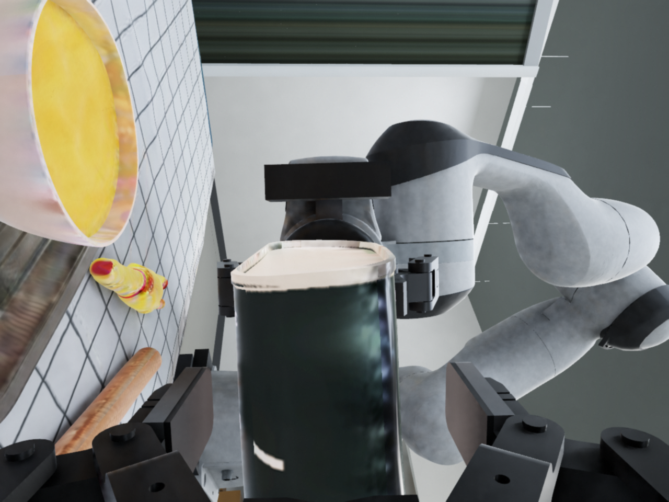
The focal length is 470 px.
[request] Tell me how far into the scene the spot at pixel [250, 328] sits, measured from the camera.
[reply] 12.3 centimeters, roughly.
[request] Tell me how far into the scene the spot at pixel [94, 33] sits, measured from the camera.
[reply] 24.2 centimeters, roughly.
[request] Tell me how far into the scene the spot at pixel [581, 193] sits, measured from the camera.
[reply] 52.4 centimeters, roughly.
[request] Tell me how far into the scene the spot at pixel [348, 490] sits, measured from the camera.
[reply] 12.3 centimeters, roughly.
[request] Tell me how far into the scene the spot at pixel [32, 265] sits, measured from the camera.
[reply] 26.5 centimeters, roughly.
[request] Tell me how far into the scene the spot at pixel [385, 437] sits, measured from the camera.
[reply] 12.6 centimeters, roughly.
